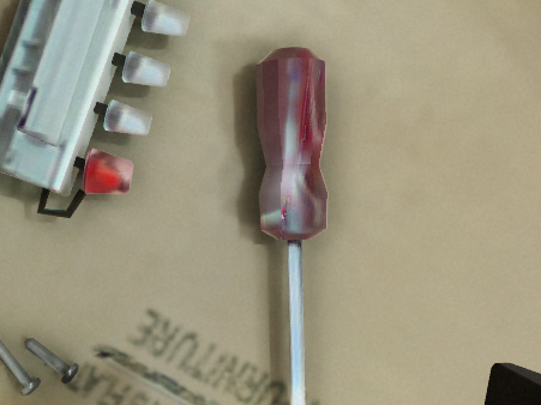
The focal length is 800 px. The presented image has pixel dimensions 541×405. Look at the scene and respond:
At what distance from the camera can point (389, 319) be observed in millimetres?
257

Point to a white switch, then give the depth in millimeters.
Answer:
[67, 12], 220 millimeters

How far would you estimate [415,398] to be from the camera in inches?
10.10

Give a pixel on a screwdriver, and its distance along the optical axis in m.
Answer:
(288,185), 0.234 m

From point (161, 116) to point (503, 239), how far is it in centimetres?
11.5

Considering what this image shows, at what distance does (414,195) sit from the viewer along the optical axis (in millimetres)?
260

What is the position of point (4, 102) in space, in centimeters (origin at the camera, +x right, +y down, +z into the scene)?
(-7.4, -2.8, 21.9)

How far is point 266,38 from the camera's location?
256 mm

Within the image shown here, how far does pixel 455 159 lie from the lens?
0.26 meters

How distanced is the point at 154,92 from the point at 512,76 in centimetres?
11.3

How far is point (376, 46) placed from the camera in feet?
0.85

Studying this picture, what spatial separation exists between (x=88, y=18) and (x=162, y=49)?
3.5 centimetres

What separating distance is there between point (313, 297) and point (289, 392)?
31 mm

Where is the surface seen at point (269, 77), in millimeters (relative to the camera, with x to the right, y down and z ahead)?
(-1, -36, 237)

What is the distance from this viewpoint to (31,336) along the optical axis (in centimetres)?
24.2

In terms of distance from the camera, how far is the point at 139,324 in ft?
0.81
